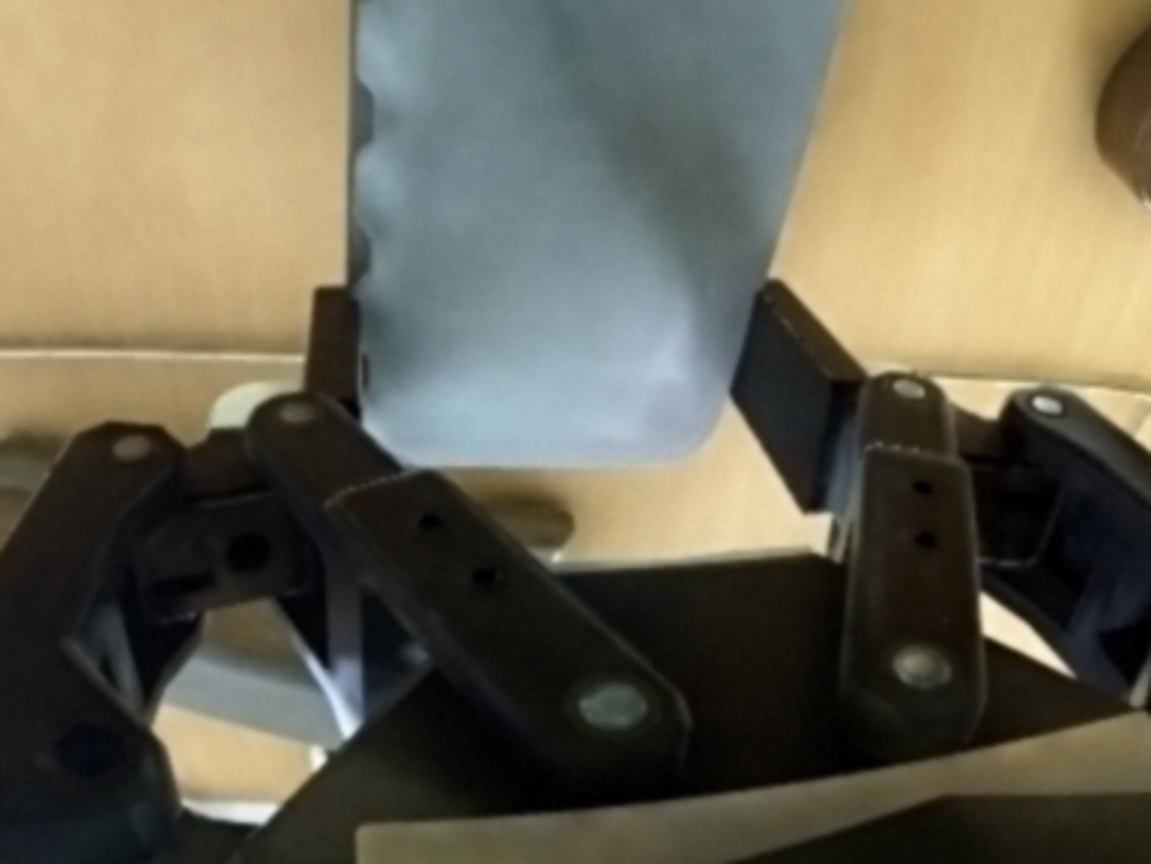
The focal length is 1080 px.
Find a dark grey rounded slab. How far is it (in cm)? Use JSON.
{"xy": [596, 49], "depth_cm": 13.1}
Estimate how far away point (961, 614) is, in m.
0.080
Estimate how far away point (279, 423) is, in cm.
11.7
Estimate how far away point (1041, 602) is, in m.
0.119
